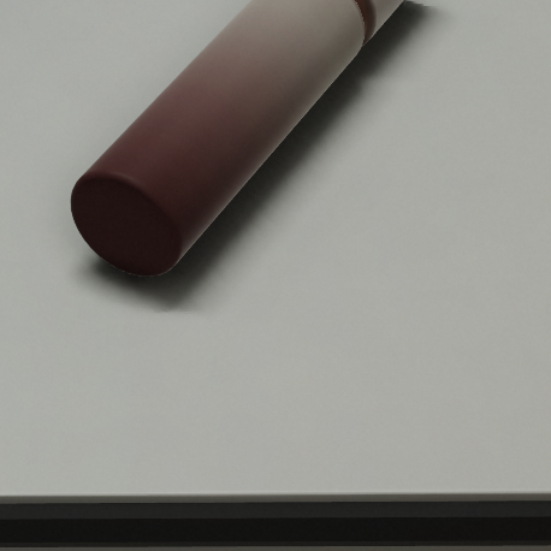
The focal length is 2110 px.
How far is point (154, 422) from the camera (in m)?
0.299
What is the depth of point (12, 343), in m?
0.314
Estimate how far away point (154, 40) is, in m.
0.375
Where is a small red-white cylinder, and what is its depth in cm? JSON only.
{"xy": [132, 224], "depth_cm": 31.6}
